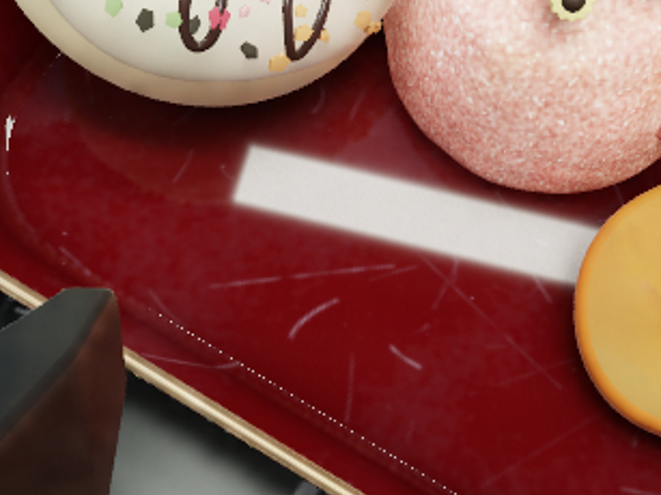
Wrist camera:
Q1. Tell me the distance from the viewpoint to point x=584, y=35. Report lengths in centimetres.
A1. 17.0 centimeters.

Q2. Which of the pink round pastry at pixel x=560, y=44 or point x=362, y=143 is the shorter distance from the camera?
A2. The pink round pastry at pixel x=560, y=44.

Q3. How far is point x=123, y=446 from where the picture was taken? Report lengths in centimetres.
A3. 18.7 centimeters.

Q4. Can you tell me whether point x=237, y=29 or point x=54, y=57 is closer to the camera?
A4. Point x=237, y=29.

Q5. What depth does the camera see point x=160, y=31 at? Report lengths in centimetres.
A5. 16.9 centimeters.

Q6. What's the range from the camera to point x=162, y=328? Report lengths in centimetres.
A6. 18.8 centimeters.

Q7. Give an estimate of the distance between the pink round pastry at pixel x=560, y=44 and point x=162, y=328. Report lengths in centimetres.
A7. 7.3 centimeters.

